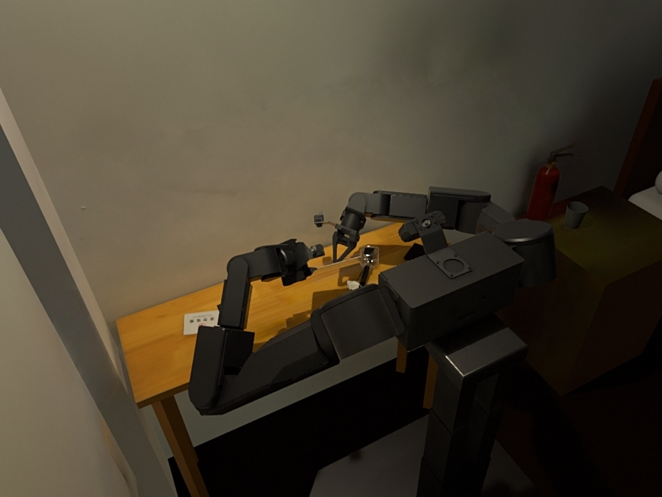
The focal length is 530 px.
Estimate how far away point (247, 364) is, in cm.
104.9
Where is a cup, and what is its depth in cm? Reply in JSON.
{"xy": [580, 209], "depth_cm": 190.7}
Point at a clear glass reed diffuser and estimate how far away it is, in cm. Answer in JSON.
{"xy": [372, 253], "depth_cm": 154.5}
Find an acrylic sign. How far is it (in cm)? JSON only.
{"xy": [345, 268], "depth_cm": 146.0}
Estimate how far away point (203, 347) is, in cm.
110.0
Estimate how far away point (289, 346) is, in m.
1.001
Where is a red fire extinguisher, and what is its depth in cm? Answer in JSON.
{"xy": [543, 186], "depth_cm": 186.6}
